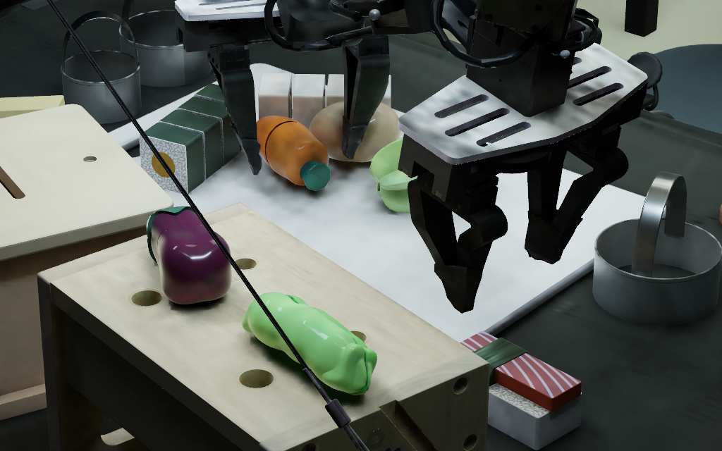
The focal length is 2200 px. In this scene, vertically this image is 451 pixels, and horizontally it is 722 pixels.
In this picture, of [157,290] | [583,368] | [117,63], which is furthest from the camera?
[117,63]

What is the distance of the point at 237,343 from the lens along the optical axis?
1057mm

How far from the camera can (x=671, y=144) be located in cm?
153.4

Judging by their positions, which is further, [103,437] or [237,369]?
[103,437]

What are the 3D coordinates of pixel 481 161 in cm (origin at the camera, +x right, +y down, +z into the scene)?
(6.0, -3.2, 108.8)

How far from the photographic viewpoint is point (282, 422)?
3.273 feet

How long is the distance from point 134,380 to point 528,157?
0.224 metres

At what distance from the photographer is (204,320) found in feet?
3.530

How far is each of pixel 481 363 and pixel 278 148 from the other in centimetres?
43.9

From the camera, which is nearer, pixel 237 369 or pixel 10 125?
pixel 237 369

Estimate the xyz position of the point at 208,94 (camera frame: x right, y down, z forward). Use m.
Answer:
(-0.104, -0.090, 1.499)

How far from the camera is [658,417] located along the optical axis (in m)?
1.231

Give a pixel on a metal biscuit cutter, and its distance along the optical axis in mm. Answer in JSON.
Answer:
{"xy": [656, 295], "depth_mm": 1308}

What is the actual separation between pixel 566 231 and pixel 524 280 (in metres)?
0.166

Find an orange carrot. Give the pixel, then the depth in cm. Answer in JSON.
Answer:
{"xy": [295, 144], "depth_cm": 144.2}

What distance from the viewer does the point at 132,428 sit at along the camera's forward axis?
1.094 meters

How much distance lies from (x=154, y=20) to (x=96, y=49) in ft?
0.173

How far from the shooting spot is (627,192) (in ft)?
4.764

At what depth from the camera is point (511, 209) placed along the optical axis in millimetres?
1431
